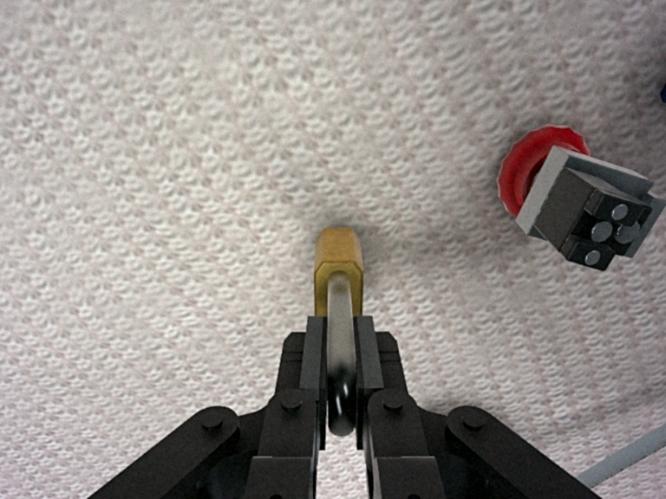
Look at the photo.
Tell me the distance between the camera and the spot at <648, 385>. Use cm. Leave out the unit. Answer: 24.6
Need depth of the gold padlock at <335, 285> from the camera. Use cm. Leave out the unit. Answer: 17.1
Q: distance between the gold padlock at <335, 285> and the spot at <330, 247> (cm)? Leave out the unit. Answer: 2.3
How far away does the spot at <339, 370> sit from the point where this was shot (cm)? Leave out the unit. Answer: 13.4
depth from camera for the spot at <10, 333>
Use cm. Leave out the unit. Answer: 23.4
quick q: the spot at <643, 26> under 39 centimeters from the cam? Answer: yes
